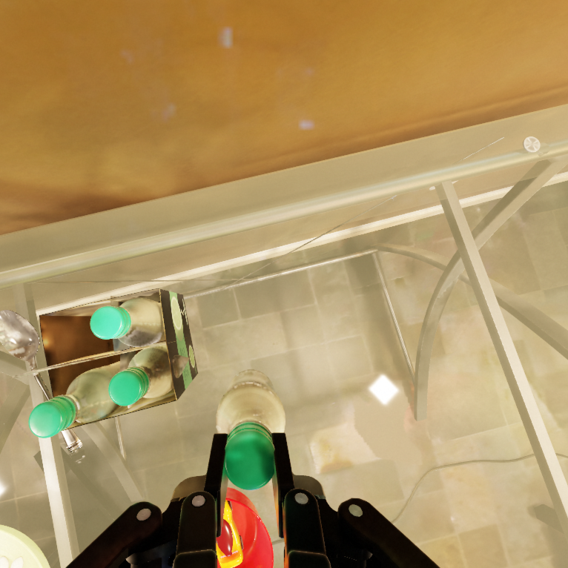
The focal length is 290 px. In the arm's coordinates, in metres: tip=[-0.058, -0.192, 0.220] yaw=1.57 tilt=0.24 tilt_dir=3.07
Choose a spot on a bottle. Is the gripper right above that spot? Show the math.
Bottle: pixel (260, 402)
Spot straight below the gripper: (245, 387)
Error right in the picture ≈ 0.008 m
Error up in the picture ≈ 0.016 m, after correcting for the viewing angle (in raw pixels, the point is below the landing spot)
Picture right, in the arm's axes = (cos(yaw), sin(yaw)) = (cos(1.57), sin(1.57)) = (0.001, 1.000)
Picture up, in the arm's axes = (-sin(yaw), cos(yaw)) = (-1.000, 0.001)
Move = error right × picture right + error up × picture up = 0.008 × (0.001, 1.000) + 0.016 × (-1.000, 0.001) = (-0.016, 0.008) m
New position = tip + move = (-0.058, -0.192) + (-0.016, 0.008) = (-0.074, -0.184) m
Length of the move = √((-0.016)² + 0.008²) = 0.018 m
Lined up (within 0.02 m)? 0.018 < 0.02, so yes
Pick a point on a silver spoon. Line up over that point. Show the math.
Silver spoon: pixel (16, 342)
Spot straight below the gripper: (245, 387)
Error right in the picture ≈ -0.295 m
Error up in the picture ≈ 0.039 m
Picture right, in the arm's axes = (cos(yaw), sin(yaw)) = (cos(1.57), sin(1.57)) = (0.001, 1.000)
Picture up, in the arm's axes = (-sin(yaw), cos(yaw)) = (-1.000, 0.001)
Move = error right × picture right + error up × picture up = -0.295 × (0.001, 1.000) + 0.039 × (-1.000, 0.001) = (-0.039, -0.295) m
New position = tip + move = (-0.058, -0.192) + (-0.039, -0.295) = (-0.097, -0.487) m
Length of the move = √((-0.039)² + (-0.295)²) = 0.298 m
Lined up to begin with (within 0.02 m)? 0.298 ≥ 0.02, so no
